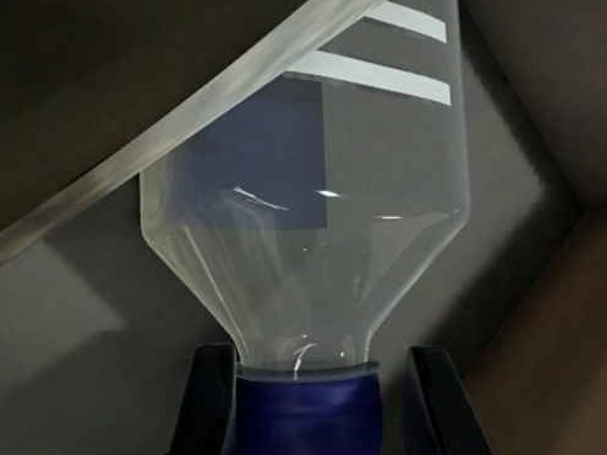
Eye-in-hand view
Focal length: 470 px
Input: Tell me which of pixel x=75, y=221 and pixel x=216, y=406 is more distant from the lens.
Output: Pixel x=75, y=221 is further.
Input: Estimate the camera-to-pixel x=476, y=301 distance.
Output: Approximately 17.1 cm.
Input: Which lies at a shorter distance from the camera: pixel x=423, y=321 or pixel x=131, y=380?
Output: Going with pixel x=131, y=380.
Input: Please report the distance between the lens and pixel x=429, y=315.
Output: Maybe 16.0 cm.
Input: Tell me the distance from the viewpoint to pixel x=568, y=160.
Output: Close to 19.7 cm.
